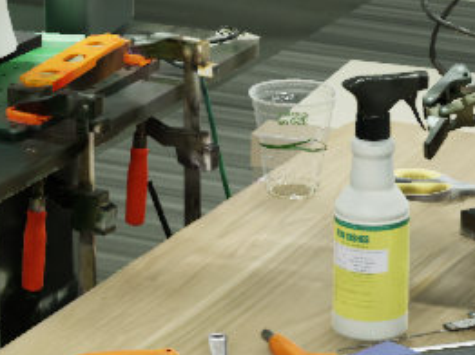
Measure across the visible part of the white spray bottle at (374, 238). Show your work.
Real size ≈ 6.9 cm
Endpoints: (333, 238), (409, 239)
Size in pixels = √((409 − 333)² + (239 − 238)²) = 76 px
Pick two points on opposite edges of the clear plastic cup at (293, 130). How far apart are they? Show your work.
Real size ≈ 13.3 cm
Endpoints: (293, 79), (293, 201)
Size in pixels = 201 − 79 = 122 px
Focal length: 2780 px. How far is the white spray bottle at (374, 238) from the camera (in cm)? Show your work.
Distance from the camera = focal length × real size / size in pixels = 2780 × 6.9 / 76 = 252.4 cm
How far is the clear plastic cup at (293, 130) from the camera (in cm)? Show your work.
Distance from the camera = focal length × real size / size in pixels = 2780 × 13.3 / 122 = 303.1 cm
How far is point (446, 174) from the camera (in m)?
3.003
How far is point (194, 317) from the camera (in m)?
2.590
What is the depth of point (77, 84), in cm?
278.4
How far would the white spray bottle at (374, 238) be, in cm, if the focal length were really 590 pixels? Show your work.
Distance from the camera = focal length × real size / size in pixels = 590 × 6.9 / 76 = 53.6 cm
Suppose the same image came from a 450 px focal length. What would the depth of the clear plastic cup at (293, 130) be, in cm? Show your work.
Distance from the camera = focal length × real size / size in pixels = 450 × 13.3 / 122 = 49.1 cm
